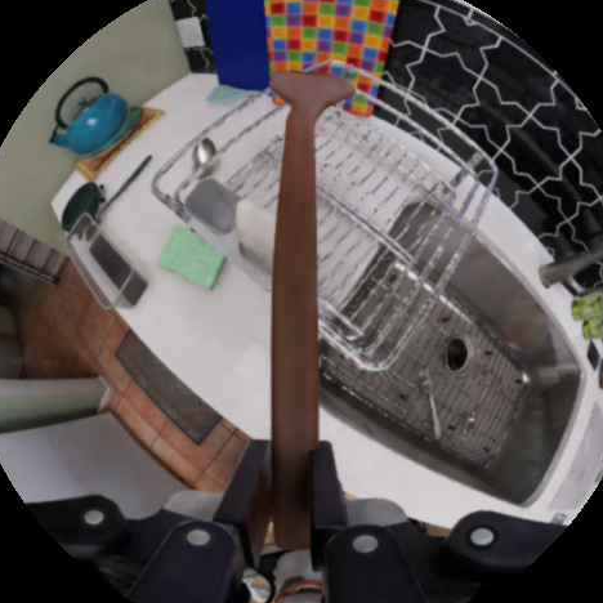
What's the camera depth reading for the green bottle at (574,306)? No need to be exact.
around 30 centimetres
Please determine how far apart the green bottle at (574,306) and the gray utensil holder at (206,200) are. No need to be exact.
around 80 centimetres
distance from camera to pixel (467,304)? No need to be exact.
around 54 centimetres
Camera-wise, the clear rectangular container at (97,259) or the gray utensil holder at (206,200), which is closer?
the gray utensil holder
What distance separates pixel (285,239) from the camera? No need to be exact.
around 8 centimetres
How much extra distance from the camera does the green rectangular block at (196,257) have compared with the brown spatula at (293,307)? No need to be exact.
around 24 centimetres
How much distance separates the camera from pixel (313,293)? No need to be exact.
around 8 centimetres
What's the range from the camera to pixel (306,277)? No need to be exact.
around 8 centimetres
